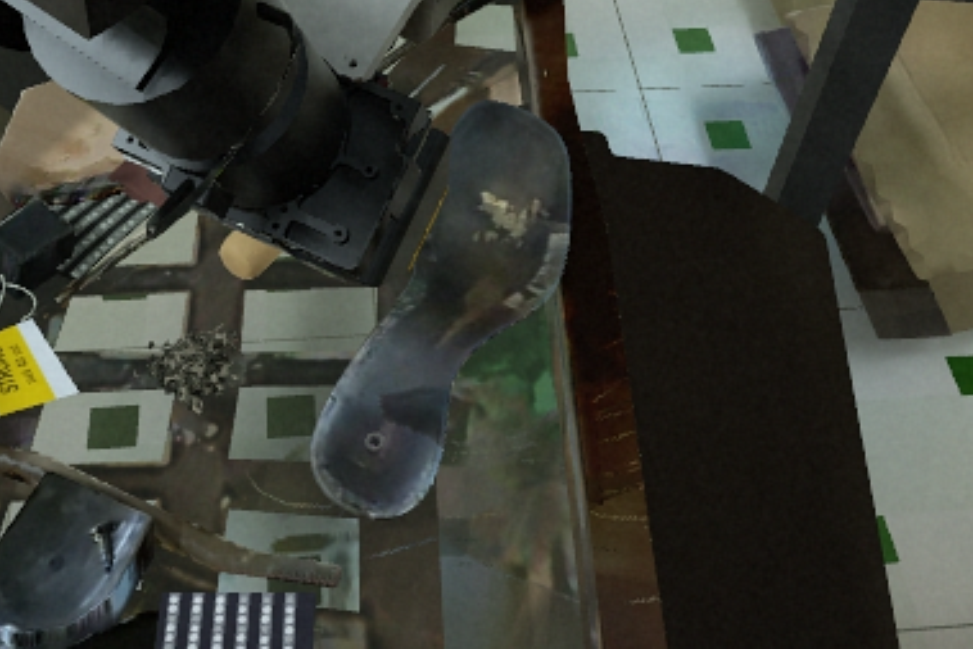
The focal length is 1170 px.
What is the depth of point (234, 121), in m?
0.31
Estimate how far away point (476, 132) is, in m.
0.59
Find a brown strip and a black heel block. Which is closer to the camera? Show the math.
Brown strip: pixel (327, 573), depth ~ 45.7 cm
Black heel block: pixel (3, 250), depth ~ 52.7 cm
Depths: 45.7 < 52.7
Closer: brown strip
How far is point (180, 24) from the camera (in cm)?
27.5
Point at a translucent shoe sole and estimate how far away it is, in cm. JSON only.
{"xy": [519, 214], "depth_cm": 57.2}
